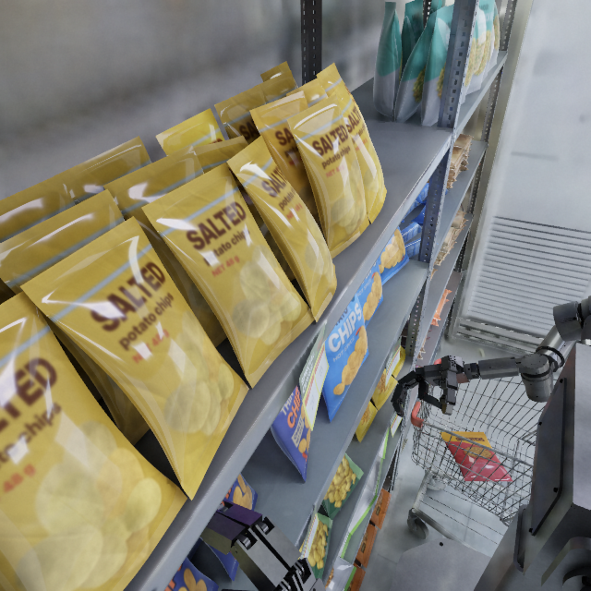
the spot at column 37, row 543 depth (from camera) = 24.5 cm
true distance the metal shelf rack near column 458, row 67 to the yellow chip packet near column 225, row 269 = 84.4 cm
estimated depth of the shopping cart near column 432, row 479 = 196.7 cm
